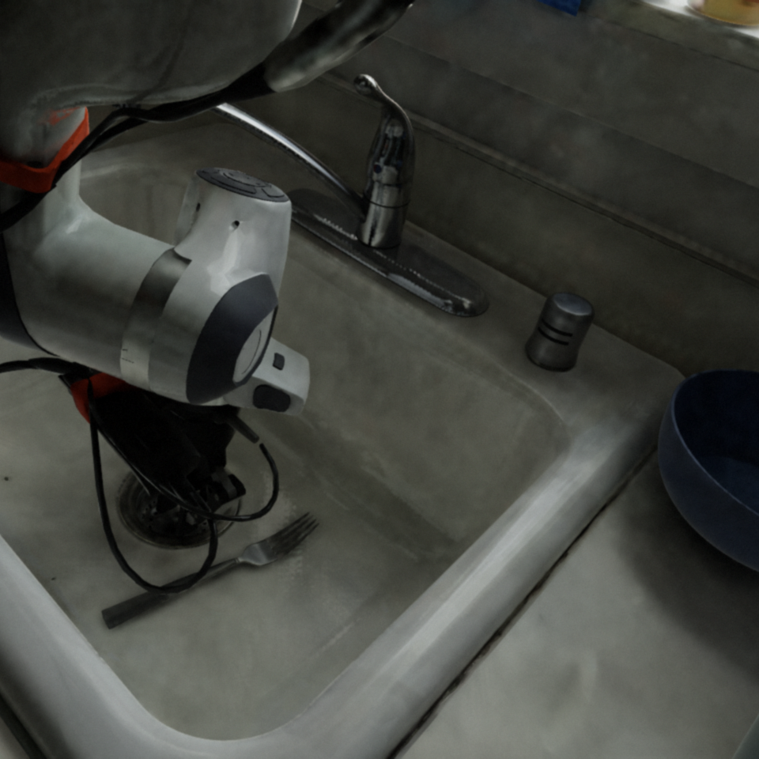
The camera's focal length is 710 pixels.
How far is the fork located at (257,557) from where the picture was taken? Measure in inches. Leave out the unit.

25.3

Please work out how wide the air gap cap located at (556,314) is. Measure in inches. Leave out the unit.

1.6

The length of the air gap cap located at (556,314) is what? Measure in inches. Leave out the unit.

2.6

